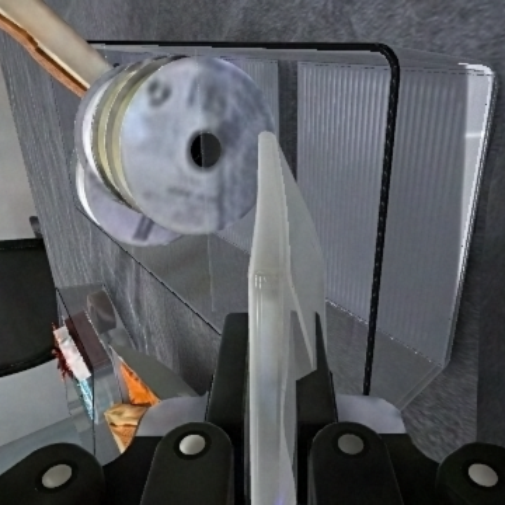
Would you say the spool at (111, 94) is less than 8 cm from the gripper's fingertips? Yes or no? No
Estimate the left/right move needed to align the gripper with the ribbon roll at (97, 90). 9.1 cm to the left, more or less.
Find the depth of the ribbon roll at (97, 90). I'd estimate 25.3 cm.
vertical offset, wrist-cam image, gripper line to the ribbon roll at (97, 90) Jog 4.3 cm up.
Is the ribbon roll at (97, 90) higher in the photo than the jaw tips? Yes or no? Yes.
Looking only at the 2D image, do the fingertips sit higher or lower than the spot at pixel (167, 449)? In the 2D image, the fingertips appear higher than the spot at pixel (167, 449).
